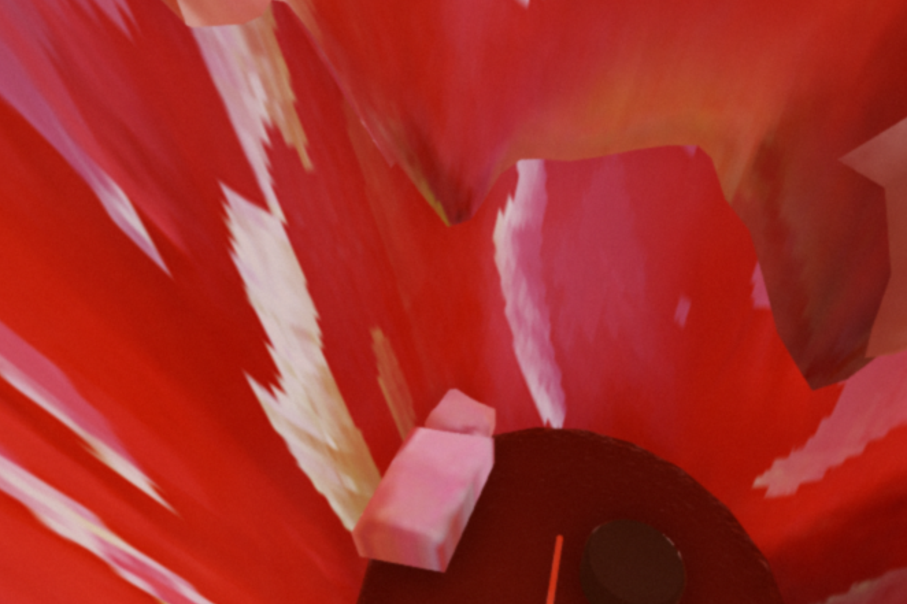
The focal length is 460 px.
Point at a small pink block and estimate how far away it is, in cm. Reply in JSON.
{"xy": [445, 488], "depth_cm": 15.3}
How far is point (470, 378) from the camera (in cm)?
20.9
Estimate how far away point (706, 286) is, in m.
0.17
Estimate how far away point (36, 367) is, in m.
0.08
